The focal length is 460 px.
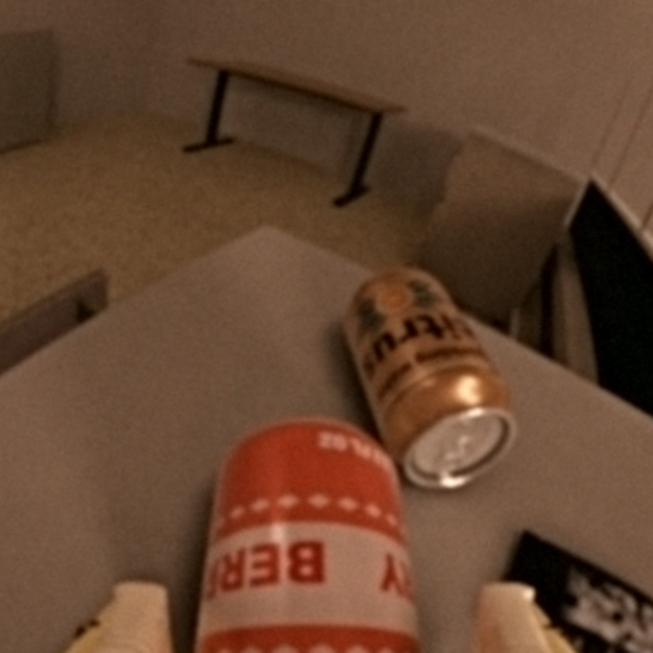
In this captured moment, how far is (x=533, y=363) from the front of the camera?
1.132ft

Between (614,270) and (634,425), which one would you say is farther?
(614,270)

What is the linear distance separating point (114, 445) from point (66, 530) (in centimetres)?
4.7

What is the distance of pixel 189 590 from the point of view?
146 millimetres

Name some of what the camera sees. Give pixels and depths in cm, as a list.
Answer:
- orange can [425, 394]: 19.2 cm

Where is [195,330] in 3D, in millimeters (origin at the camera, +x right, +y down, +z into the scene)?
(-78, 2, 268)

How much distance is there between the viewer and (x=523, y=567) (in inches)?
7.14

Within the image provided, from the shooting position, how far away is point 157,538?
159mm

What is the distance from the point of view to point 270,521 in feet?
0.38

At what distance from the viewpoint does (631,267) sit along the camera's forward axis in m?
1.32

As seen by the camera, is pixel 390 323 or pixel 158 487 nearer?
pixel 158 487

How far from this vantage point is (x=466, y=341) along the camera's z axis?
214 millimetres

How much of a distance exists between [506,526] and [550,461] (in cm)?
7.1

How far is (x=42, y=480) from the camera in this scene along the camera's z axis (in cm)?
16.2

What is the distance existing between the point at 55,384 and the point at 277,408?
116 millimetres

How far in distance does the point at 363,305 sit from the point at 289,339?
0.06m

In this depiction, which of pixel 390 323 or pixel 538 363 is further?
pixel 538 363

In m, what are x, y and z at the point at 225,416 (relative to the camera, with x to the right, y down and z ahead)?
(-0.050, 0.044, 0.221)
